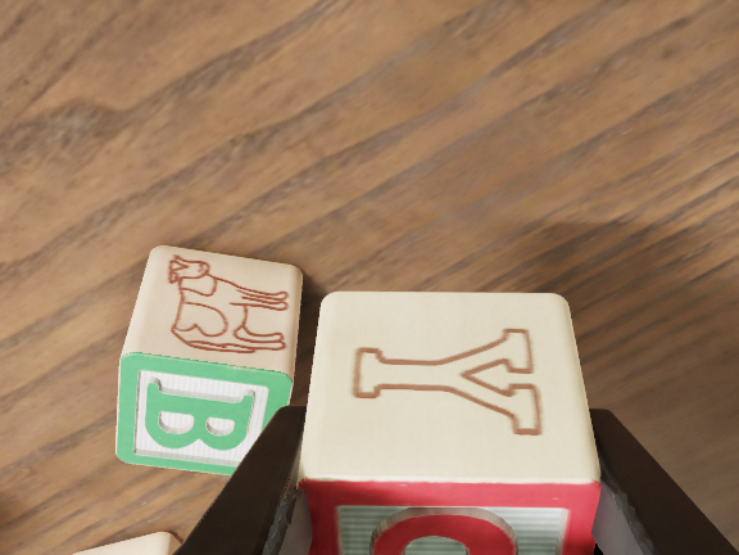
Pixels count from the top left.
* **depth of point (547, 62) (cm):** 16
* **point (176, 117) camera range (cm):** 17
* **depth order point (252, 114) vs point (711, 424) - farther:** point (711, 424)
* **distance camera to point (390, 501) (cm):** 9
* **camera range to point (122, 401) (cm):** 18
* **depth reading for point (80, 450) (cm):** 23
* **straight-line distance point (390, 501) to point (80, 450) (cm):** 15
